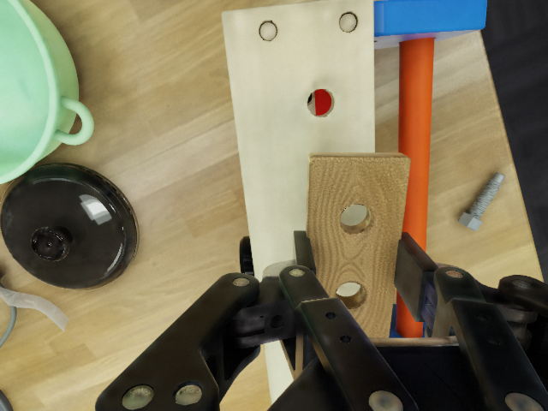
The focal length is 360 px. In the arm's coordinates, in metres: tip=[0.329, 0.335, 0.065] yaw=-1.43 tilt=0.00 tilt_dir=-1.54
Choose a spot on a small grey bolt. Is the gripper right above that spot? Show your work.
Small grey bolt: pixel (472, 217)
Going straight down, the gripper lands at: (336, 224)
Offset right in the image ≈ 0.134 m
Offset up in the image ≈ -0.034 m
Image right, in the arm's axes = (cos(yaw), sin(yaw)) = (cos(-1.43), sin(-1.43)) = (0.140, -0.990)
Image up, in the arm's axes = (-sin(yaw), cos(yaw)) = (0.990, 0.140)
Move = offset right * image right + offset up * image up = 0.134 * (0.140, -0.990) + (-0.034) * (0.990, 0.140) = (-0.015, -0.137) m
Goal = tip + move = (0.329, 0.335) + (-0.015, -0.137) = (0.314, 0.198) m
Distance to move = sqrt((-0.015)^2 + (-0.137)^2) = 0.138 m
Lined up (within 0.02 m)? 0.138 >= 0.02, so no
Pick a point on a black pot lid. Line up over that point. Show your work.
Black pot lid: pixel (93, 223)
Going straight down, the gripper lands at: (336, 224)
Offset right in the image ≈ -0.192 m
Offset up in the image ≈ -0.041 m
Image right, in the arm's axes = (cos(yaw), sin(yaw)) = (cos(-1.43), sin(-1.43)) = (0.140, -0.990)
Image up, in the arm's axes = (-sin(yaw), cos(yaw)) = (0.990, 0.140)
Move = offset right * image right + offset up * image up = -0.192 * (0.140, -0.990) + (-0.041) * (0.990, 0.140) = (-0.067, 0.184) m
Goal = tip + move = (0.329, 0.335) + (-0.067, 0.184) = (0.262, 0.519) m
Distance to move = sqrt((-0.067)^2 + 0.184^2) = 0.196 m
Lined up before moving (within 0.02 m)? 0.196 >= 0.02, so no
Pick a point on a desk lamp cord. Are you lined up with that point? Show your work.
Desk lamp cord: pixel (14, 314)
Going straight down, the gripper lands at: (336, 224)
Offset right in the image ≈ -0.287 m
Offset up in the image ≈ -0.137 m
Image right, in the arm's axes = (cos(yaw), sin(yaw)) = (cos(-1.43), sin(-1.43)) = (0.140, -0.990)
Image up, in the arm's axes = (-sin(yaw), cos(yaw)) = (0.990, 0.140)
Move = offset right * image right + offset up * image up = -0.287 * (0.140, -0.990) + (-0.137) * (0.990, 0.140) = (-0.176, 0.265) m
Goal = tip + move = (0.329, 0.335) + (-0.176, 0.265) = (0.153, 0.600) m
Distance to move = sqrt((-0.176)^2 + 0.265^2) = 0.318 m
Lined up (within 0.02 m)? 0.318 >= 0.02, so no
